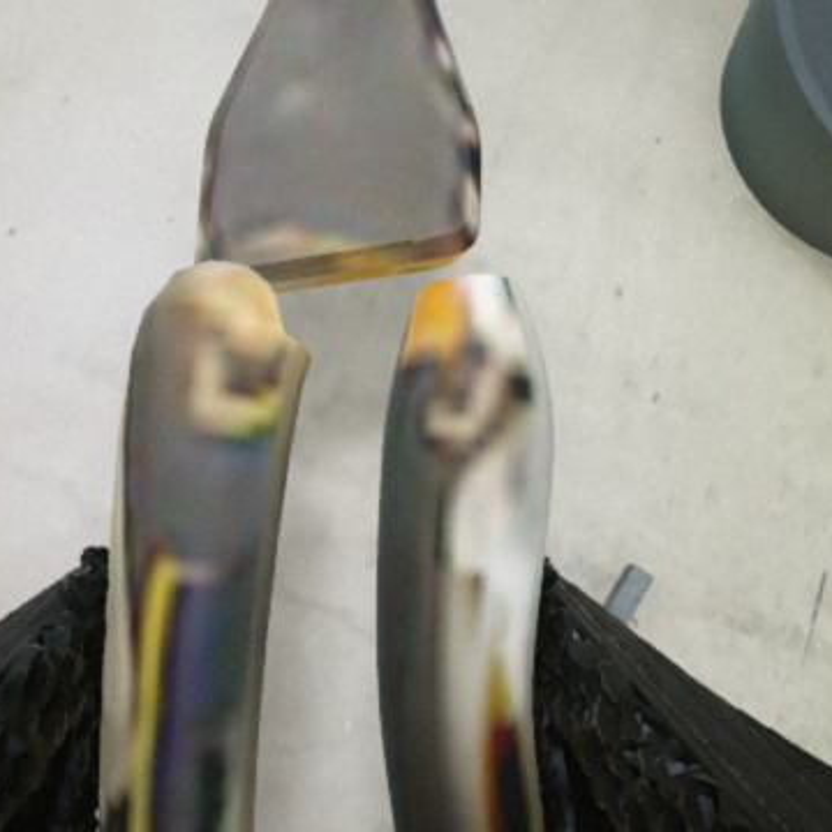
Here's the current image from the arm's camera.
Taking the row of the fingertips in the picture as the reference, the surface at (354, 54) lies above it.
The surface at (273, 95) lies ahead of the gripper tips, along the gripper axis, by 2.8 cm.
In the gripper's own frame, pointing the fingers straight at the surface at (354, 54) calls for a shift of 0.4 cm right and 6.4 cm up.
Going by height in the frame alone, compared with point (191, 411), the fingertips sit lower.
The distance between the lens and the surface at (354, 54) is 9.6 cm.
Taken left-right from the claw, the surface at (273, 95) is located 0.7 cm left.
